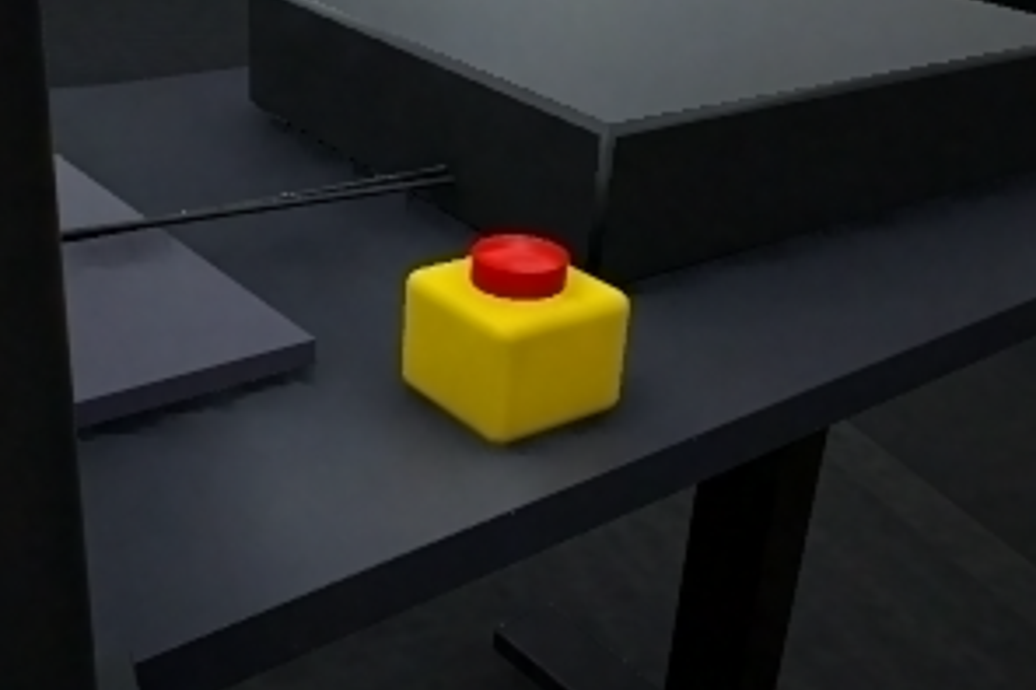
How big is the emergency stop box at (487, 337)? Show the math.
Physical span ≈ 9.0 cm
Endpoints: (406, 333), (622, 346)
Span in pixels = √((622 − 406)² + (346 − 333)²) = 216 px
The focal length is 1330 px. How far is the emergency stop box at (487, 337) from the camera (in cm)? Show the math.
Depth = focal length × physical span / span in pixels = 1330 × 9.0 / 216 = 55.4 cm
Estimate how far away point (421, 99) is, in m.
0.753
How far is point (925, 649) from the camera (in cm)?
159.4
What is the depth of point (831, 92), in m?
0.723
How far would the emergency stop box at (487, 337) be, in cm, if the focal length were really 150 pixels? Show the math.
Depth = focal length × physical span / span in pixels = 150 × 9.0 / 216 = 6.2 cm
